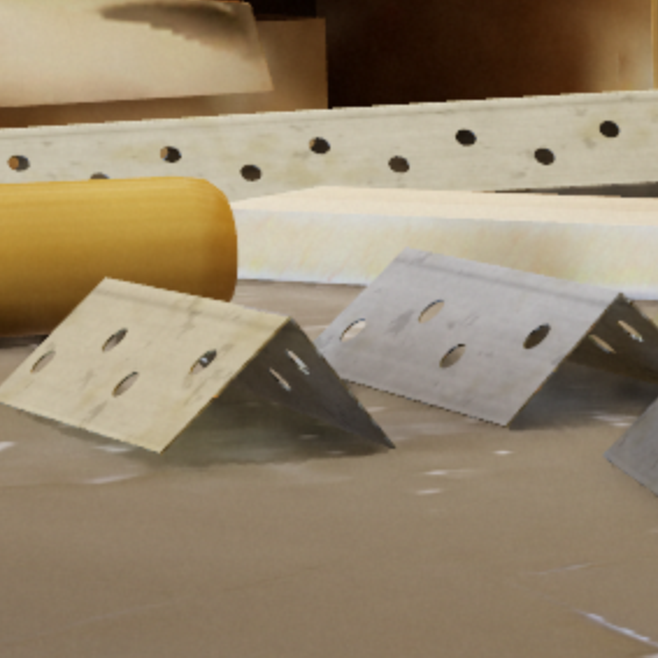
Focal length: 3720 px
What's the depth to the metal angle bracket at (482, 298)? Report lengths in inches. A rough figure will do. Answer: 26 inches
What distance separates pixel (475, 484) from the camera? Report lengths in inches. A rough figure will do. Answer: 22 inches
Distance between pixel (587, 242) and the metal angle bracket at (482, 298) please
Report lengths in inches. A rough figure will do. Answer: 5 inches
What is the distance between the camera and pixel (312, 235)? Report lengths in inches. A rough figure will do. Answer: 32 inches
